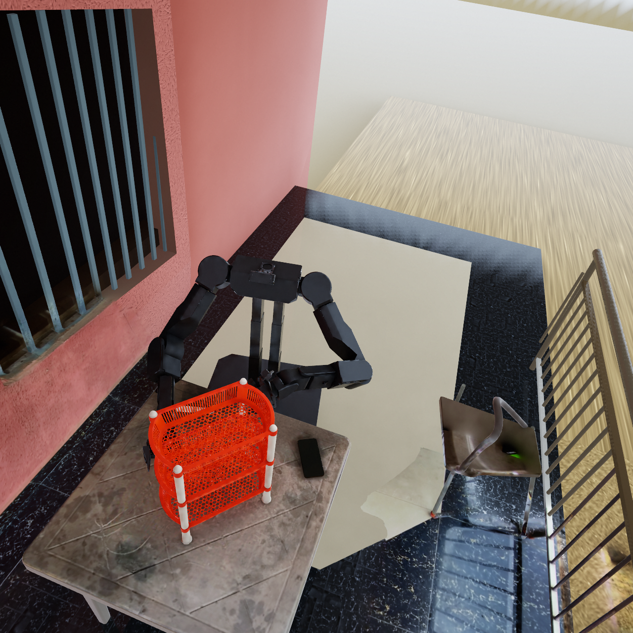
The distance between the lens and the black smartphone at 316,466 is 1.76 m.
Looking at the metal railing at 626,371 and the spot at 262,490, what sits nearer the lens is the spot at 262,490.
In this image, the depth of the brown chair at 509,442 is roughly 2.27 m.
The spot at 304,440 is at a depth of 1.84 m.
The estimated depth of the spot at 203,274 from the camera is 1.82 m.
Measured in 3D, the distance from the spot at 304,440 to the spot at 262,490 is 0.31 m.
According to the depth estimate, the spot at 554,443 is 2.52 m from the camera.
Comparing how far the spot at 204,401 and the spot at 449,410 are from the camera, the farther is the spot at 449,410.
